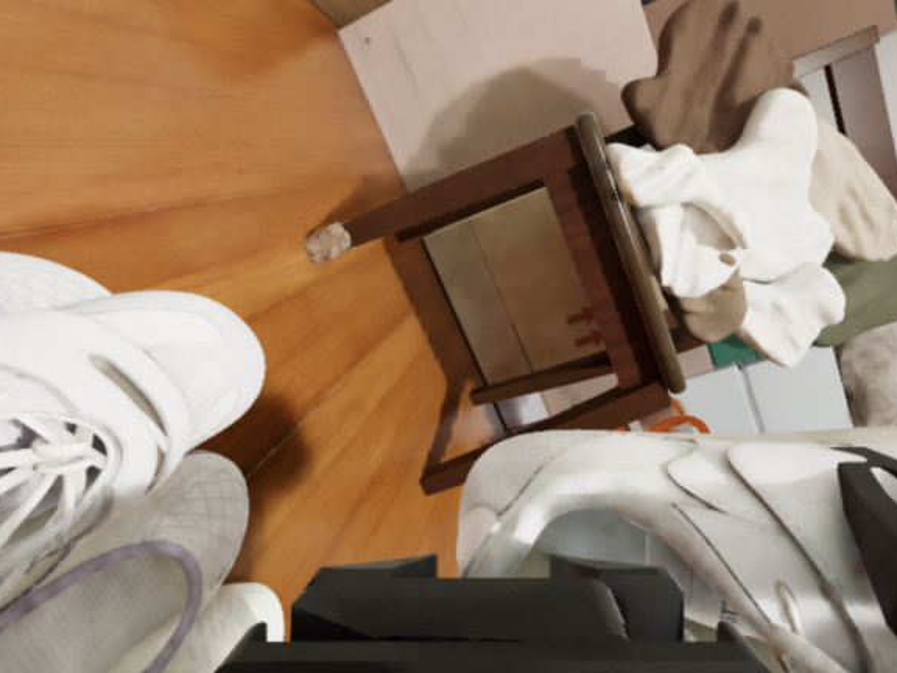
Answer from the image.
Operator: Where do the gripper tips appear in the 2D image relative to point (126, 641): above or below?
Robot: above
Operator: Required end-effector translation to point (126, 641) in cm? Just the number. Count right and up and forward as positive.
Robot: [-23.7, -11.3, 14.5]
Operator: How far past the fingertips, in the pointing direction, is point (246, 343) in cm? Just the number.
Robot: 12.7
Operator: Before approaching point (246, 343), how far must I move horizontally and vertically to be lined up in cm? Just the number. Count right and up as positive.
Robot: [-15.1, 8.0]
